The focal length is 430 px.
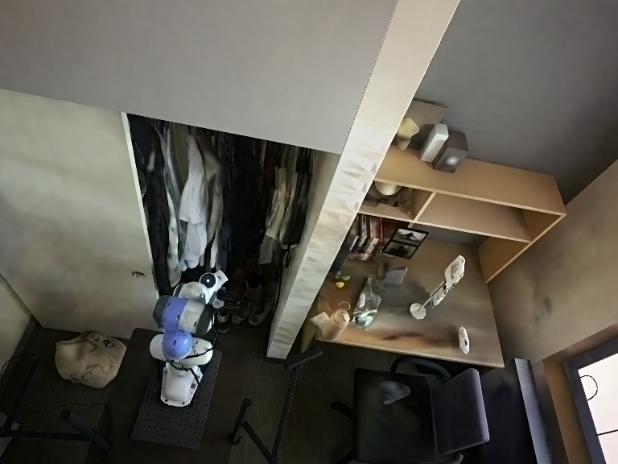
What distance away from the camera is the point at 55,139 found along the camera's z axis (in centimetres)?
140.6

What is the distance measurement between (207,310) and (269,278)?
1676mm

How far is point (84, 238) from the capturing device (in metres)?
1.890

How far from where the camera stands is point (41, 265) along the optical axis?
6.948 ft

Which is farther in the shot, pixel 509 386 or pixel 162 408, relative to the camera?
pixel 509 386

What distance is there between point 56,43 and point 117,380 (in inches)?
61.33

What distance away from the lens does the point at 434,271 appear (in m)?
2.762

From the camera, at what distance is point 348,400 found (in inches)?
116.37

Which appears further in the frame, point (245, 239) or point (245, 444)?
point (245, 444)

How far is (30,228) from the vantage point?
185.1cm

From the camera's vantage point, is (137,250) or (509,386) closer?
(137,250)

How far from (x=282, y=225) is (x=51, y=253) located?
108.8 centimetres

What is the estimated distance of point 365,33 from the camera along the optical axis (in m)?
1.007

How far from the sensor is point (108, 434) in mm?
1917

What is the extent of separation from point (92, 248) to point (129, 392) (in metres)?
0.701

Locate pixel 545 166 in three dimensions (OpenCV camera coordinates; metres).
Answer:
(1.264, -0.350, 2.299)

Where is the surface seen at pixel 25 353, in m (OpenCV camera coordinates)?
(-1.783, 0.761, 2.710)
